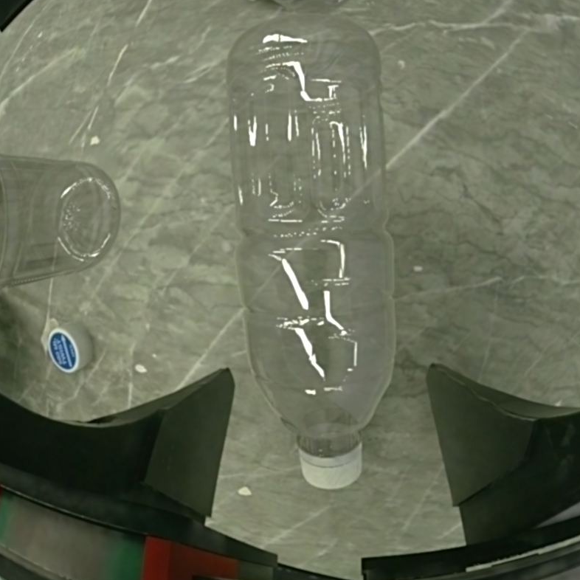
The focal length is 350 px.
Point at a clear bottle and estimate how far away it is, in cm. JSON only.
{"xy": [296, 251], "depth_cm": 10.9}
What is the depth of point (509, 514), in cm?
7.1
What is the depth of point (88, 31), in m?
0.133
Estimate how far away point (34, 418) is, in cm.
4.3
